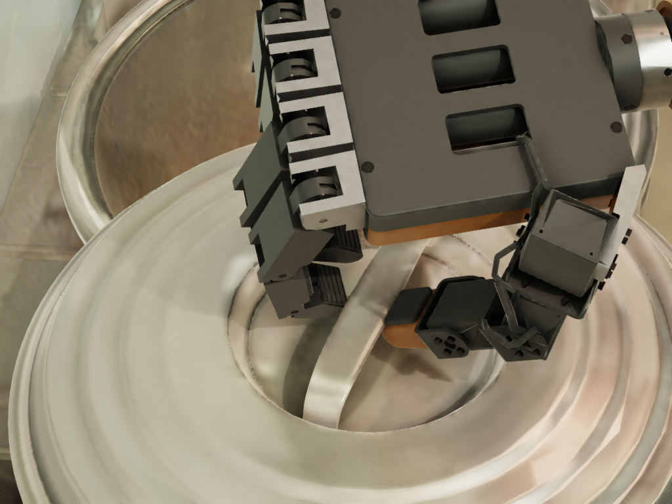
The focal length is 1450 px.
Q: Tell me the distance from the viewpoint to pixel <182, 24>.
A: 108.1 cm
Q: Does pixel <447, 206> or pixel <323, 283> sit farther from the camera?
A: pixel <323, 283>
Q: How far is pixel <293, 259> from where the picture was taken?
A: 65.4 cm
Q: Would you say pixel <197, 502> lies more than 100 cm from where the camera is?
A: no
Q: Find which of pixel <233, 245> and pixel <562, 134> lies farther from the camera.
A: pixel <233, 245>
Q: how far apart pixel <562, 134> and pixel <323, 283>
A: 15.6 cm
